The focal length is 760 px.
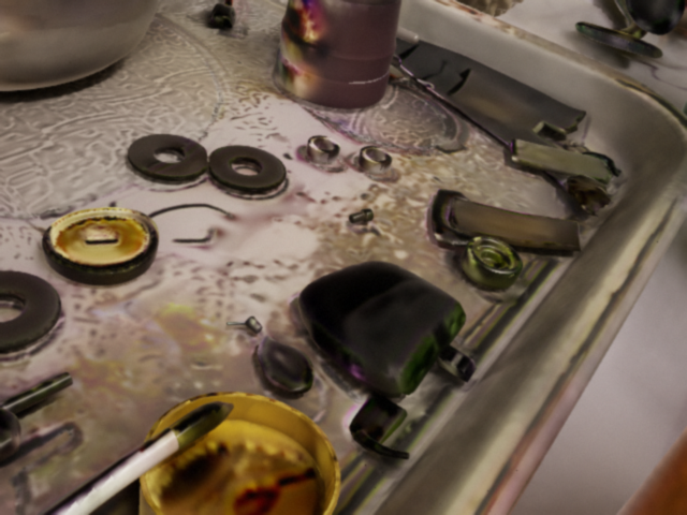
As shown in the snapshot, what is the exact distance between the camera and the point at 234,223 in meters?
0.210

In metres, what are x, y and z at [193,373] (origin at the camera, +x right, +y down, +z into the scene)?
(-0.032, 0.025, 0.165)

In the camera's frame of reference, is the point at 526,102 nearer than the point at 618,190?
No

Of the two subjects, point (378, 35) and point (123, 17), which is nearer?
point (123, 17)

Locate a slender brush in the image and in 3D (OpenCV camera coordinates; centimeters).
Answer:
(79, 503), at (-3.8, 3.6, 11.1)

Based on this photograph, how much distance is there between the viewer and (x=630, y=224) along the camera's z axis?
212 millimetres

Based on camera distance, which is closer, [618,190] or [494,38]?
[618,190]

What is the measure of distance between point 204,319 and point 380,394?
45mm

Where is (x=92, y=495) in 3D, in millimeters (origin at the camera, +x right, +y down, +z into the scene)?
(-37, 35, 113)

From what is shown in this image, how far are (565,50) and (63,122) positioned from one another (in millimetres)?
190

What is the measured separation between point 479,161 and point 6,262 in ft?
0.519

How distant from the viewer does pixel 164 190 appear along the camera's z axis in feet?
0.707

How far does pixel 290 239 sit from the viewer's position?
8.26 inches

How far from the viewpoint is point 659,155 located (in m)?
0.262

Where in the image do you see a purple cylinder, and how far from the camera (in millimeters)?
(336, 65), 261 millimeters

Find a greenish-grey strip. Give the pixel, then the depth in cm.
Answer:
[535,160], 26.7 cm

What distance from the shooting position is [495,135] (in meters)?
0.280

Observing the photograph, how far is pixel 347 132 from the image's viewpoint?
0.264 metres

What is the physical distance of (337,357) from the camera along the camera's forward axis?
0.171 meters

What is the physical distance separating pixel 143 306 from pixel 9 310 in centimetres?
2.9
